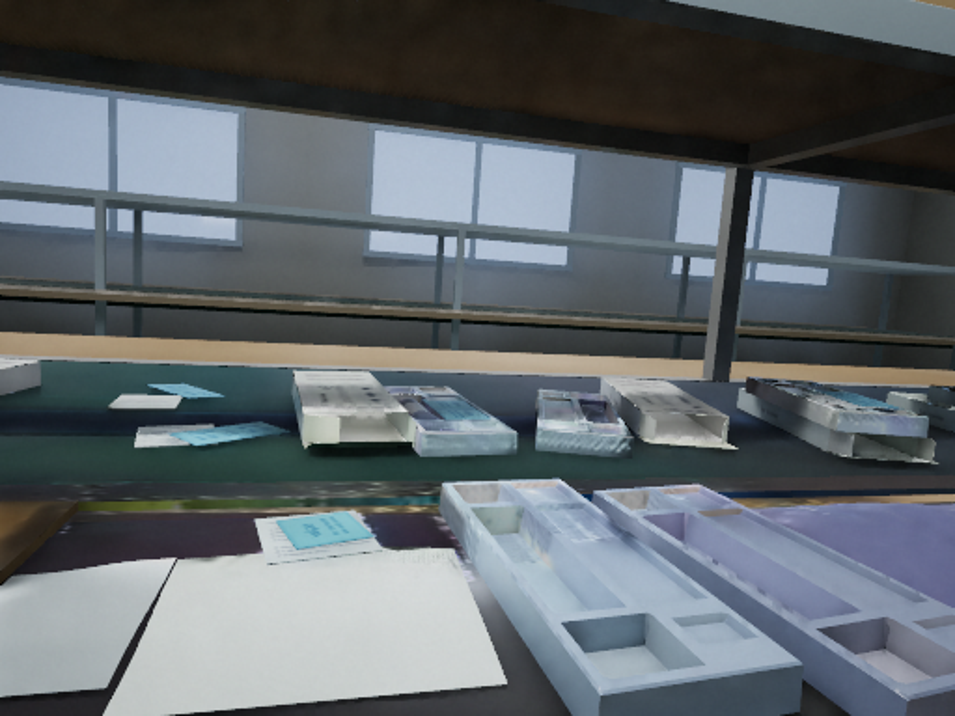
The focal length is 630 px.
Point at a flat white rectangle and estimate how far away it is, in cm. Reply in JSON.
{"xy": [293, 621], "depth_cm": 31.3}
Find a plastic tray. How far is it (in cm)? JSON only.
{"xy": [560, 420], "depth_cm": 70.4}
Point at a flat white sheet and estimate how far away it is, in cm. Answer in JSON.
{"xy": [71, 610], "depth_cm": 30.8}
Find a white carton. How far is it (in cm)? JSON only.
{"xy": [655, 405], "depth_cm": 78.4}
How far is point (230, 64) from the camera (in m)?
0.925
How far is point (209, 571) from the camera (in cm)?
36.0
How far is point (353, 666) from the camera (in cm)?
28.2
